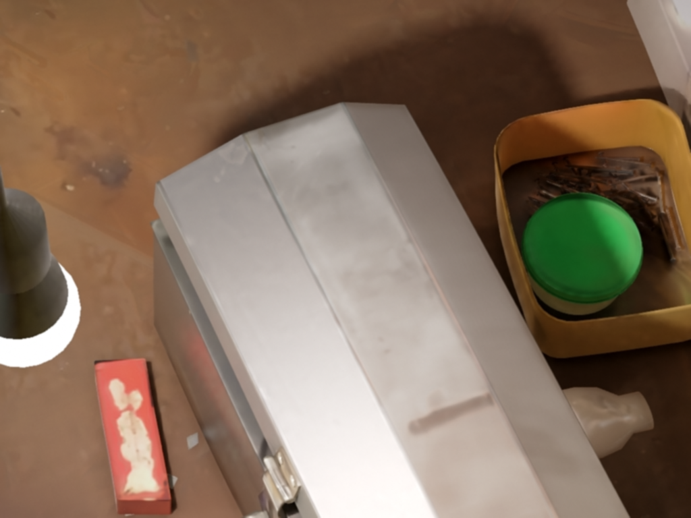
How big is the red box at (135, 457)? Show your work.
Real span ~ 12.2 cm
Opposite edges: (119, 359), (145, 514)
Span in the image = sqrt((145 - 119)**2 + (514 - 359)**2) = 157 px
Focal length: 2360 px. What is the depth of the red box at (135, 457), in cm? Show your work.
Distance = focal length * real span / span in the image = 2360 * 12.2 / 157 = 183.4 cm
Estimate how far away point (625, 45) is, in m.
2.038
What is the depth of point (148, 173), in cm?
196.2
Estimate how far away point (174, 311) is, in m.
1.773
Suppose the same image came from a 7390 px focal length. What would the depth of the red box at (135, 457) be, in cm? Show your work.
Distance = focal length * real span / span in the image = 7390 * 12.2 / 157 = 574.3 cm
